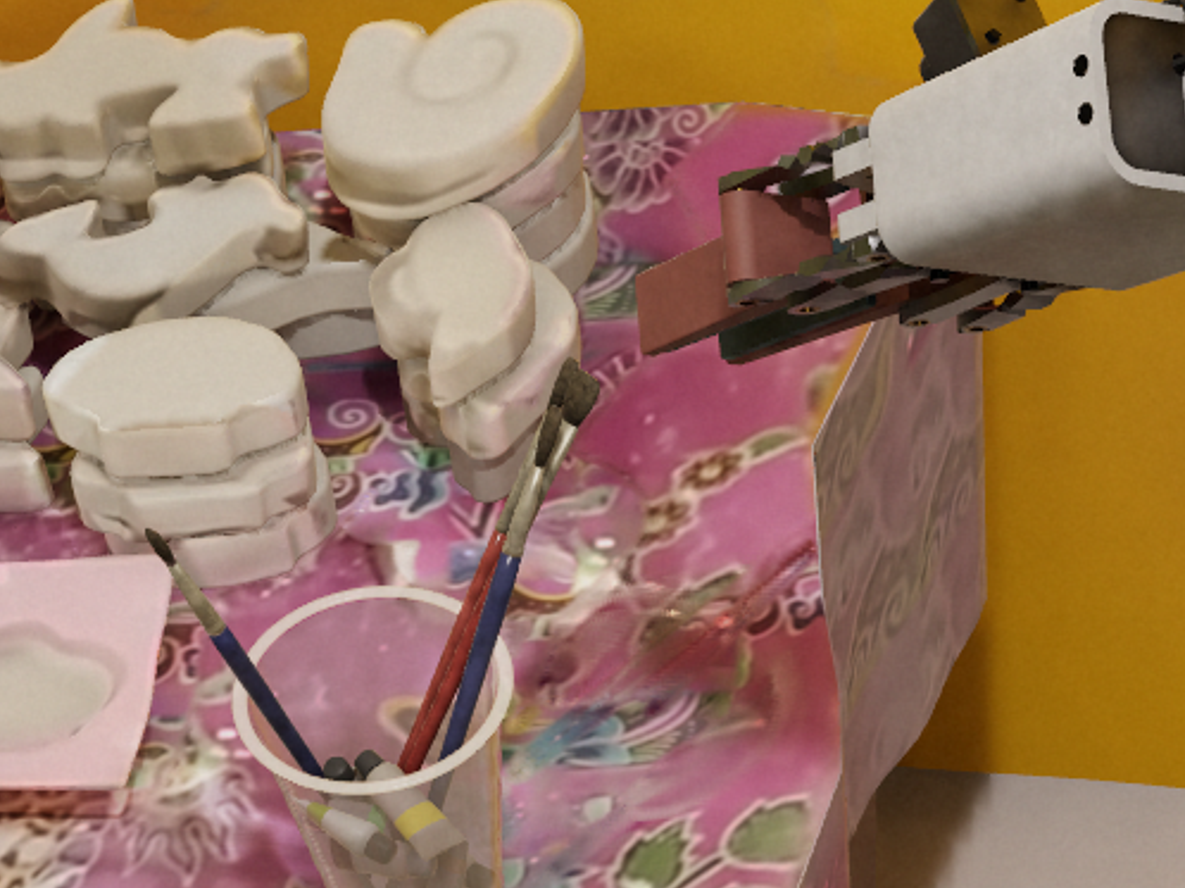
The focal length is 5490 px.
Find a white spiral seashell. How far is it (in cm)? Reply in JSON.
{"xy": [519, 86], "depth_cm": 160.0}
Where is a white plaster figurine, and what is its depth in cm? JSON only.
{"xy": [182, 408], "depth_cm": 153.9}
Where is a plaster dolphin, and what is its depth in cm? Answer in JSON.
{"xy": [158, 263], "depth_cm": 158.4}
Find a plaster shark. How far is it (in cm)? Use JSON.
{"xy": [177, 94], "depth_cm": 160.8}
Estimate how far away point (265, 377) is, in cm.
154.6
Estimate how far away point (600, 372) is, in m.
1.628
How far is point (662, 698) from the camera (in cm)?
153.1
